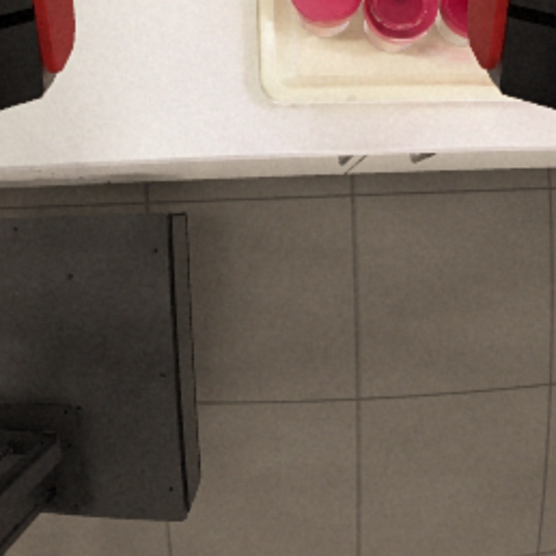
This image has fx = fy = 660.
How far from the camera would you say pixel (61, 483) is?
103.6 cm.
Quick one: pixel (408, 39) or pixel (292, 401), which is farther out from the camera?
Pixel (292, 401).
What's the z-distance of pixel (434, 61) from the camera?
48.5 cm.
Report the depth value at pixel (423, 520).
146.7 cm.
